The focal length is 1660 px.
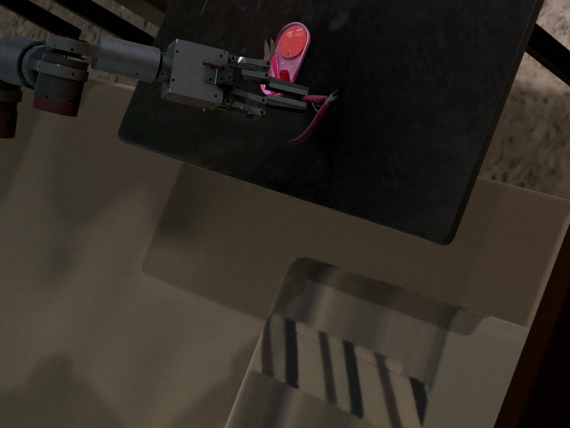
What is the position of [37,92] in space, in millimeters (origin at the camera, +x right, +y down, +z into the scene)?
(-346, -169, 2322)

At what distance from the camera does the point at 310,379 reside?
255.6 centimetres

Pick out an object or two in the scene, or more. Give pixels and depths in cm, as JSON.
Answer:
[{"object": "pink handled cutting pliers", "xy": [305, 136], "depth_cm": 243.2}, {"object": "red disc", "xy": [296, 45], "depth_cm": 258.7}]

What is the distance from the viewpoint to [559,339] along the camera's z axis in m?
2.134

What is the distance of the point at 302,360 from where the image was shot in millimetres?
2576

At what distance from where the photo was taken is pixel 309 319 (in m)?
2.592

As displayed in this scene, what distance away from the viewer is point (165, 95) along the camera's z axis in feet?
7.794

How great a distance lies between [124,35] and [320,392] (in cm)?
142.3

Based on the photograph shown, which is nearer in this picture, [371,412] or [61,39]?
[61,39]

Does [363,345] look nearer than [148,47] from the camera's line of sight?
No

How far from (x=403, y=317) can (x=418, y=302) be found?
0.033 meters

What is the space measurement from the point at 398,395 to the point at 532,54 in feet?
1.828

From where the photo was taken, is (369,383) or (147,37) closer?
(369,383)

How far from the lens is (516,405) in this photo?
211.7cm

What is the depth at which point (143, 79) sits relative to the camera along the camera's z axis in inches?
93.31

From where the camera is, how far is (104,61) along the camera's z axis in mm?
2334

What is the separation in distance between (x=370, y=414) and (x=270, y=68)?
566 mm

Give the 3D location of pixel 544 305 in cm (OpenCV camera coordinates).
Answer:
(33.4, 11.8, 213.7)
